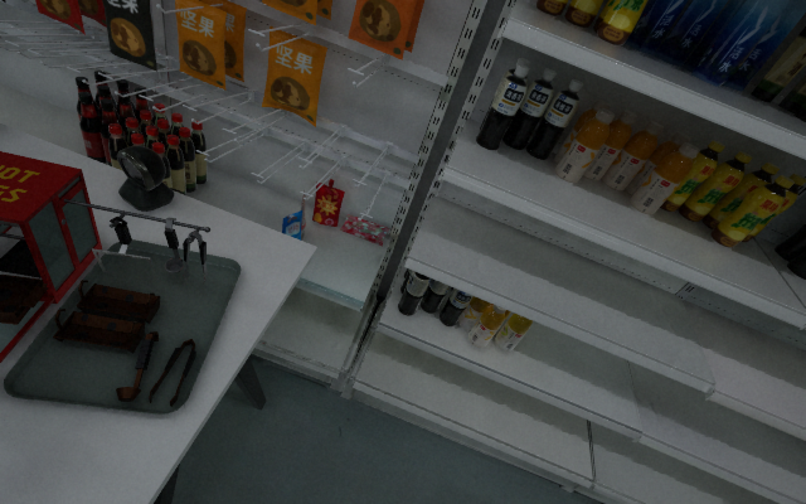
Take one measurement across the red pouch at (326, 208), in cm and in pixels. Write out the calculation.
Real size ≈ 16.5 cm
Opposite edges: (323, 224), (333, 180)
Size in the image = √((333 - 323)² + (224 - 180)²) = 45 px
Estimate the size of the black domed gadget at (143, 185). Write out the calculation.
Real size ≈ 14.4 cm
Opposite edges: (131, 146), (151, 210)
Size in the image = √((151 - 131)² + (210 - 146)²) = 67 px
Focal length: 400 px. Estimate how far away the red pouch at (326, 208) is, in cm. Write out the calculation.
Distance from the camera = focal length · real size / size in the image = 400 · 16.5 / 45 = 146.7 cm
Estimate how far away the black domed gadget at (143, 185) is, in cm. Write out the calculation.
Distance from the camera = focal length · real size / size in the image = 400 · 14.4 / 67 = 86.0 cm
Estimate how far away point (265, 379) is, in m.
1.496
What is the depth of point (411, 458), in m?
1.444
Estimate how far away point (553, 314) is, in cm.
109.7
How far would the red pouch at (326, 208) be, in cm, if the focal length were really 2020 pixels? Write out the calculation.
Distance from the camera = focal length · real size / size in the image = 2020 · 16.5 / 45 = 740.7 cm
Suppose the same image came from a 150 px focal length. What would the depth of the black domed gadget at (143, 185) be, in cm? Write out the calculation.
Distance from the camera = focal length · real size / size in the image = 150 · 14.4 / 67 = 32.2 cm
